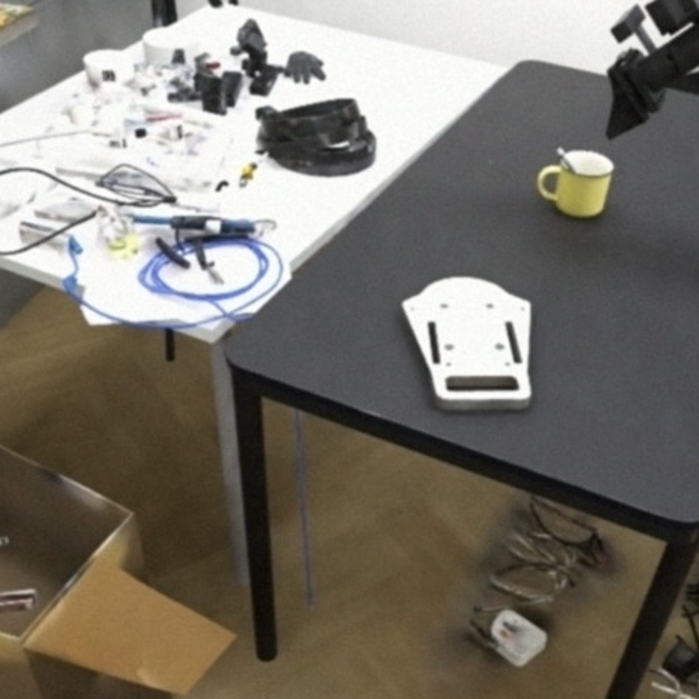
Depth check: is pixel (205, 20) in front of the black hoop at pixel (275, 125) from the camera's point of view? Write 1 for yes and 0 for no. 0
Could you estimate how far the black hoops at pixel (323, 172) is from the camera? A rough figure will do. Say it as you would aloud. one hundred seventy-six centimetres
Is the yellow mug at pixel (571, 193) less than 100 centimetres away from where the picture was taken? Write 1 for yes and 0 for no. 0
